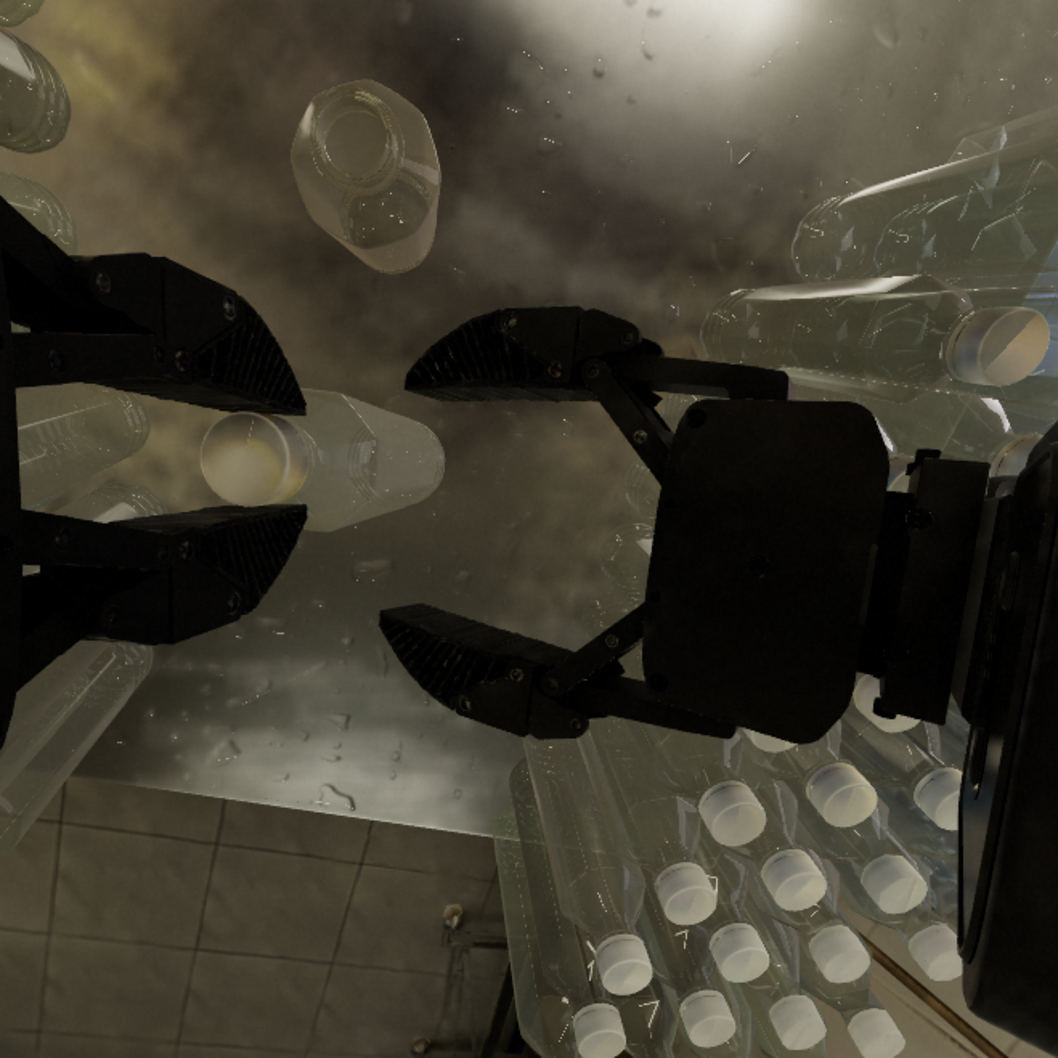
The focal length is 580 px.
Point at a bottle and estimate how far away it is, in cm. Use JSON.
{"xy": [1025, 206], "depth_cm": 24.9}
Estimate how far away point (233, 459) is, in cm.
17.6
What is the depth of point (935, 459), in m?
0.119
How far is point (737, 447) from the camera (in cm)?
14.1
